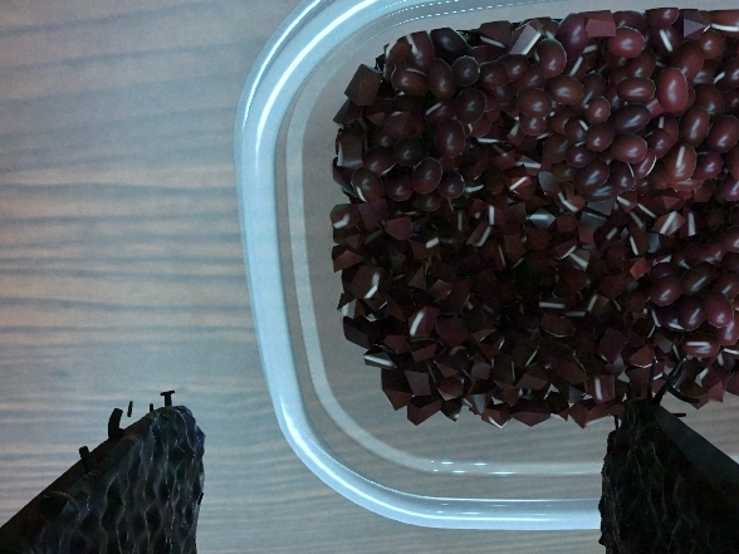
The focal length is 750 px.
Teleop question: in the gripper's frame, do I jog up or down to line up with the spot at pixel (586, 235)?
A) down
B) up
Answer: A
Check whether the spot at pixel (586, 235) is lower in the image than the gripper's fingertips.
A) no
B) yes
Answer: A
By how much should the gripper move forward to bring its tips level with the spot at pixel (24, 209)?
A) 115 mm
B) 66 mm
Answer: A
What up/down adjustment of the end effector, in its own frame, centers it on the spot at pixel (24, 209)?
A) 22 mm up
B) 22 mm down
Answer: B
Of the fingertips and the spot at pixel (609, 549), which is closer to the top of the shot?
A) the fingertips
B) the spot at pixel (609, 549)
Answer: A
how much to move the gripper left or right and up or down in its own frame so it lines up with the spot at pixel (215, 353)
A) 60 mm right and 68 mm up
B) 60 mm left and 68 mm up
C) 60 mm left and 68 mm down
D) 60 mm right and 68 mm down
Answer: C
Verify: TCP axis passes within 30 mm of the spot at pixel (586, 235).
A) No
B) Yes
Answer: A
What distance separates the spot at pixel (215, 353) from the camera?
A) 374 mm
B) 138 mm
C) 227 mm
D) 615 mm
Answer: C
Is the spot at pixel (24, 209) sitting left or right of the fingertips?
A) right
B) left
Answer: B
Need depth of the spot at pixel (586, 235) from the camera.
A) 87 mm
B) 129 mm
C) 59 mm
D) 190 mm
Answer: D
